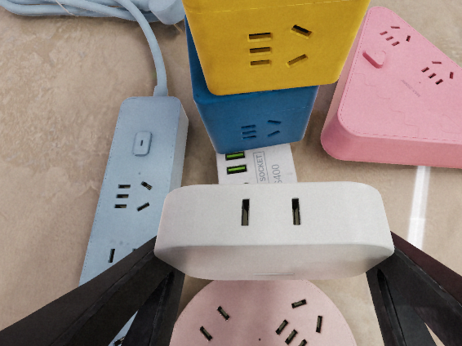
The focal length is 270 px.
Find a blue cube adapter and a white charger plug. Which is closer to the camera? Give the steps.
Blue cube adapter: at (232, 113), depth ≈ 12.9 cm
White charger plug: at (249, 220), depth ≈ 6.6 cm
Comparison: 6.6 < 12.9
Answer: white charger plug
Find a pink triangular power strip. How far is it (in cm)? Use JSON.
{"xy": [386, 105], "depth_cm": 16.9}
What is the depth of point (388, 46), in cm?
19.6
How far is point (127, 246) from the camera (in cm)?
15.7
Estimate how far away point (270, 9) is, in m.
0.08
